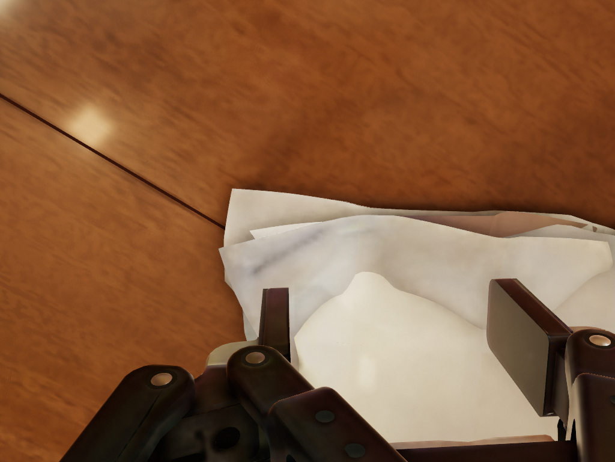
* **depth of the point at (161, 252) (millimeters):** 204
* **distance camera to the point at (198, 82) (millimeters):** 188
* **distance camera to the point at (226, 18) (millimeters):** 183
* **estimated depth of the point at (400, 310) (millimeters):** 196
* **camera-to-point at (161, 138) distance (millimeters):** 193
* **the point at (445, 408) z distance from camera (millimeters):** 197
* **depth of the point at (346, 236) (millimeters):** 193
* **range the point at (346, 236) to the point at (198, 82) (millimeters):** 72
